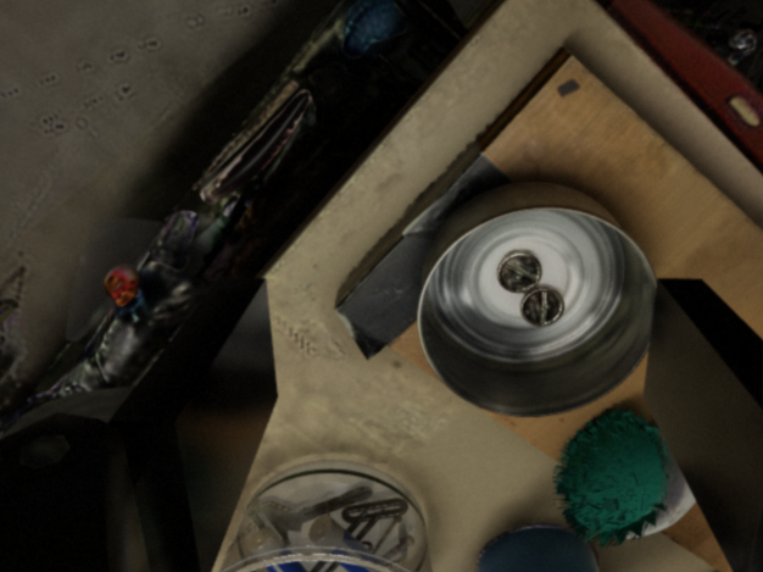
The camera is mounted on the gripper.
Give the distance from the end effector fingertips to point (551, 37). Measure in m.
about 0.174 meters
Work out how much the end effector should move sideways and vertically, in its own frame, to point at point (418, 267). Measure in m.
0.010 meters left, 0.053 meters down
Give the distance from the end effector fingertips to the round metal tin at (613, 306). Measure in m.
about 0.184 meters
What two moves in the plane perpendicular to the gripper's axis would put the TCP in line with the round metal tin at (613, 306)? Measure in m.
0.070 meters right, 0.071 meters down
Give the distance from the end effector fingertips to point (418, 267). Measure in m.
about 0.163 meters
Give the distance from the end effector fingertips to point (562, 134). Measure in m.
about 0.156 meters
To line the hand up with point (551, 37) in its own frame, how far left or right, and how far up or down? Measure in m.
0.040 meters right, 0.035 meters up
